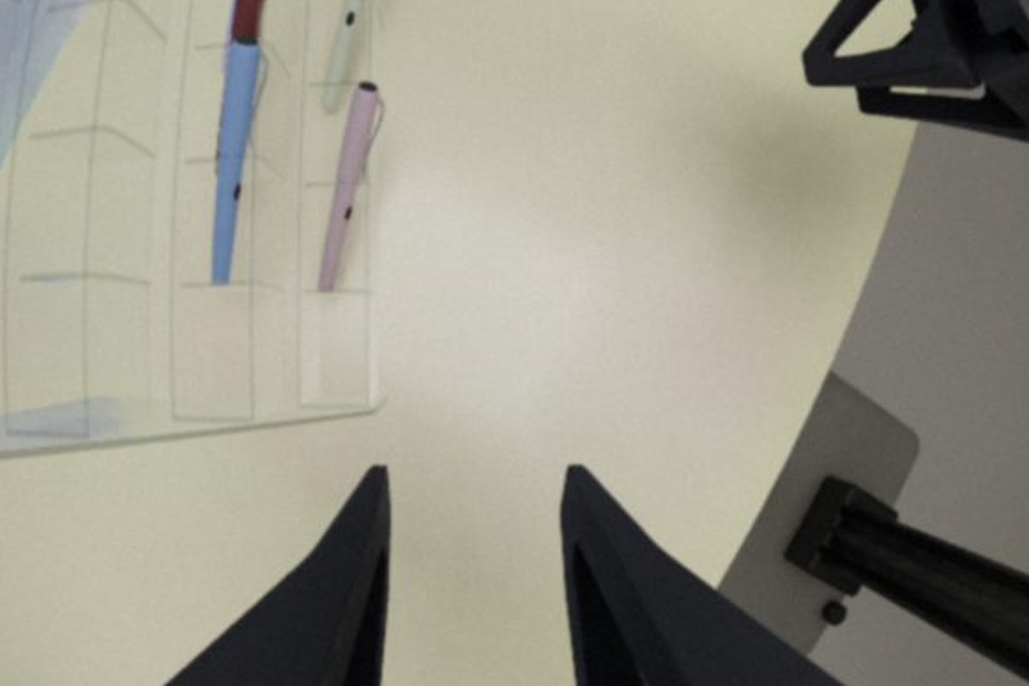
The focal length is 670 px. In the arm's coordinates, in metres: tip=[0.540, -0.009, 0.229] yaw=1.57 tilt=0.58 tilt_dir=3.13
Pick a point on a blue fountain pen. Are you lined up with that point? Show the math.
Blue fountain pen: at (232, 151)
Spot straight below the gripper: (450, 383)
Gap right in the image: about -0.100 m
Gap up in the image: about 0.114 m
Image right, in the arm's axes = (cos(yaw), sin(yaw)) = (cos(1.57), sin(1.57)) = (0.001, 1.000)
Image up, in the arm's axes = (-sin(yaw), cos(yaw)) = (-1.000, 0.001)
Move = gap right * image right + gap up * image up = -0.100 * (0.001, 1.000) + 0.114 * (-1.000, 0.001) = (-0.114, -0.100) m
Target = tip + move = (0.540, -0.009) + (-0.114, -0.100) = (0.426, -0.109) m
Length of the move = sqrt((-0.114)^2 + (-0.100)^2) = 0.152 m
Lined up (within 0.02 m)? 0.152 >= 0.02, so no
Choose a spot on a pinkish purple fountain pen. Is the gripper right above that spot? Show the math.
Pinkish purple fountain pen: at (359, 108)
Spot straight below the gripper: (450, 383)
Gap right in the image: about -0.046 m
Gap up in the image: about 0.144 m
Image right, in the arm's axes = (cos(yaw), sin(yaw)) = (cos(1.57), sin(1.57)) = (0.001, 1.000)
Image up, in the arm's axes = (-sin(yaw), cos(yaw)) = (-1.000, 0.001)
Move = gap right * image right + gap up * image up = -0.046 * (0.001, 1.000) + 0.144 * (-1.000, 0.001) = (-0.144, -0.046) m
Target = tip + move = (0.540, -0.009) + (-0.144, -0.046) = (0.396, -0.055) m
Length of the move = sqrt((-0.144)^2 + (-0.046)^2) = 0.151 m
Lined up (within 0.02 m)? 0.151 >= 0.02, so no
